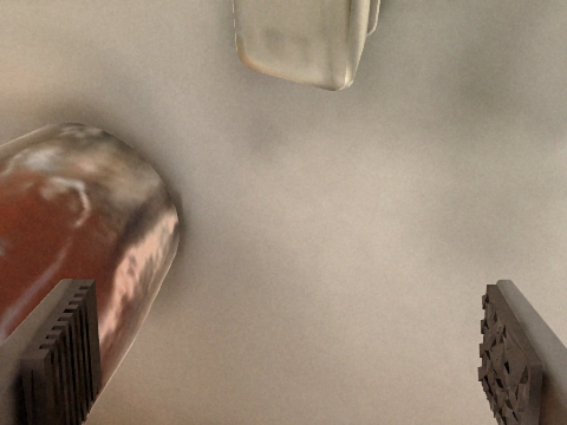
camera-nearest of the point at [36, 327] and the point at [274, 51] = point at [36, 327]
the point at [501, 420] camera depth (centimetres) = 16.7
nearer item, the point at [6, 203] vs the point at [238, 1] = point at [238, 1]
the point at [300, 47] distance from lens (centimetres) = 21.5
